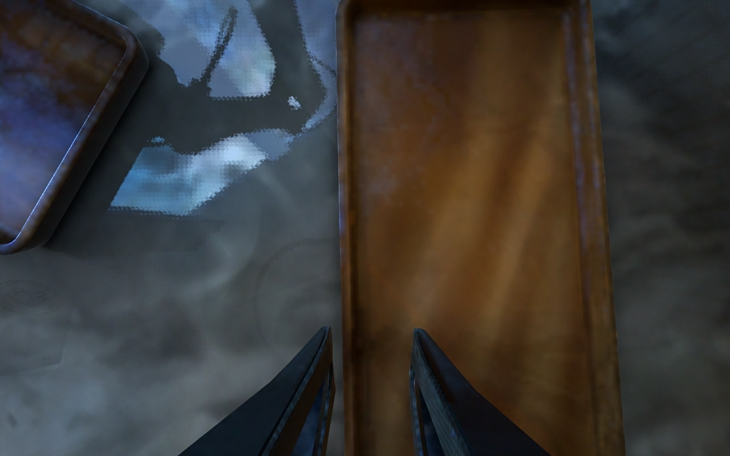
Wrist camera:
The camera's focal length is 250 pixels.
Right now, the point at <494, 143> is 10.4 centimetres from the gripper tips.
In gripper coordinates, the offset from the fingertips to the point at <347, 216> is 1.1 centimetres to the left, 3.9 centimetres up and 3.2 centimetres forward.
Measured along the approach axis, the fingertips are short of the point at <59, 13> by 7.5 centimetres.
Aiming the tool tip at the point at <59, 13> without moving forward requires 15.2 centimetres to the left and 12.6 centimetres up.
